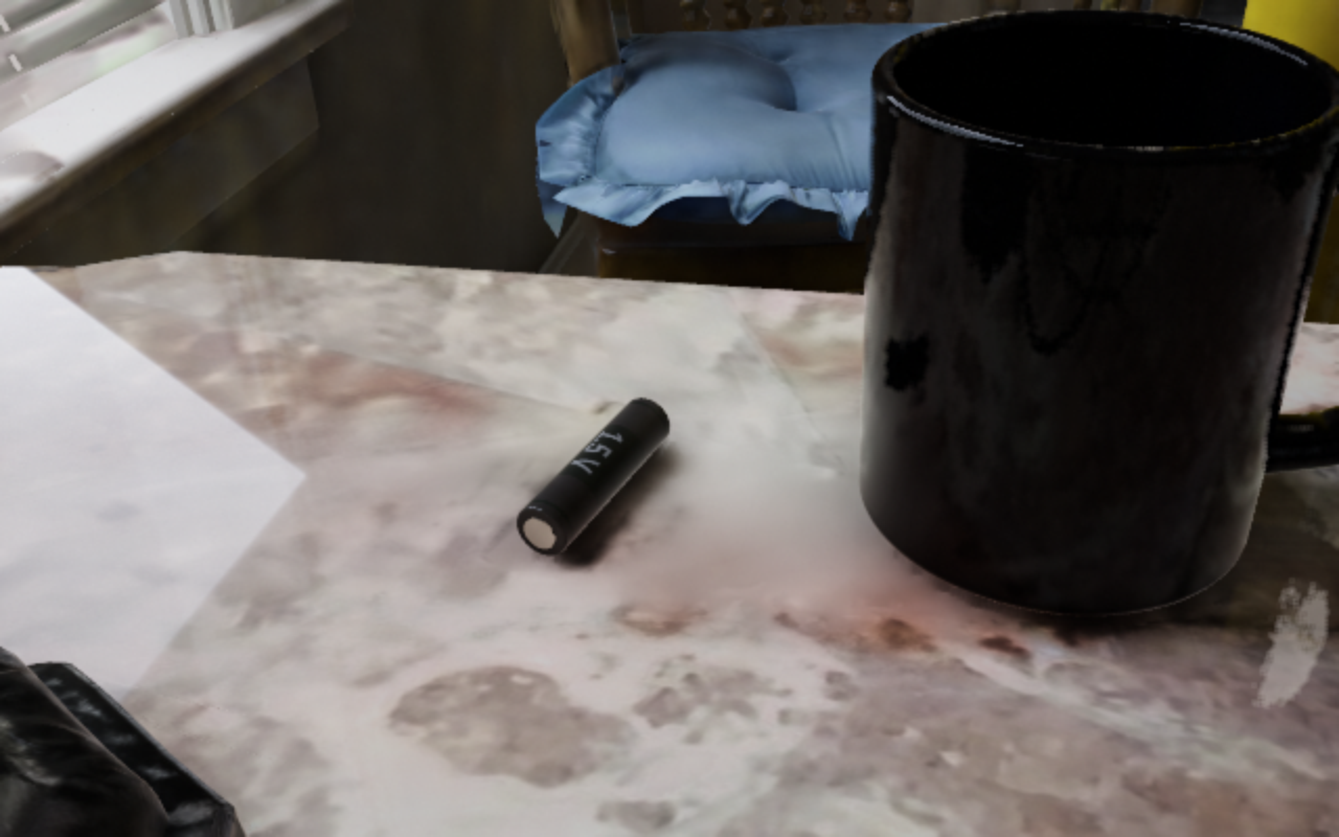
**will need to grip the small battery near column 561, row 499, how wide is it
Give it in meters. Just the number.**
0.012

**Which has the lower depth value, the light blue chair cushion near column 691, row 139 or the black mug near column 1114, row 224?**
black mug

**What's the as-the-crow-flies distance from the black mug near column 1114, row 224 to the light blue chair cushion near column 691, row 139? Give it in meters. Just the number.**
0.573

